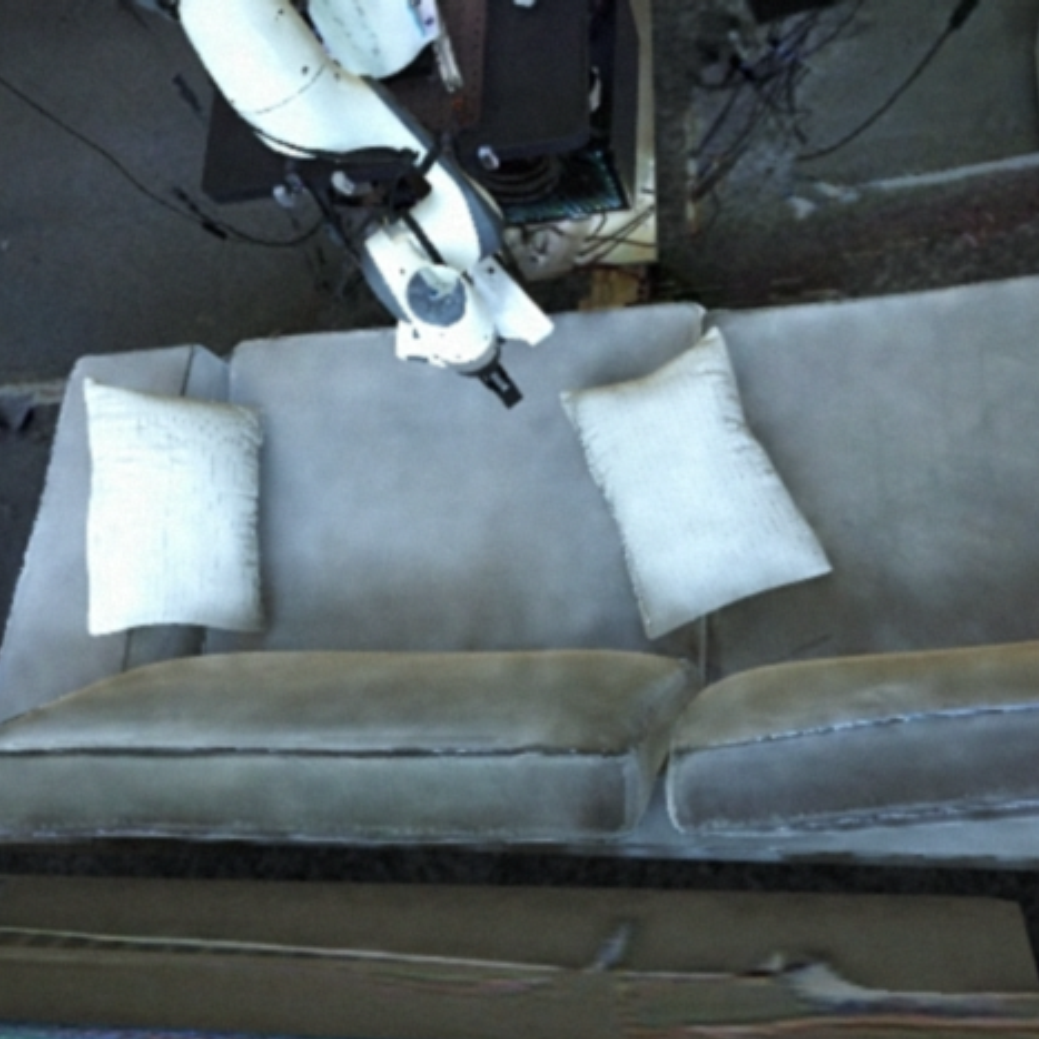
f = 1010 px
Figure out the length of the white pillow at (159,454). around 1.2 ft
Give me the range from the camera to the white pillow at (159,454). It's 5.1 ft away.
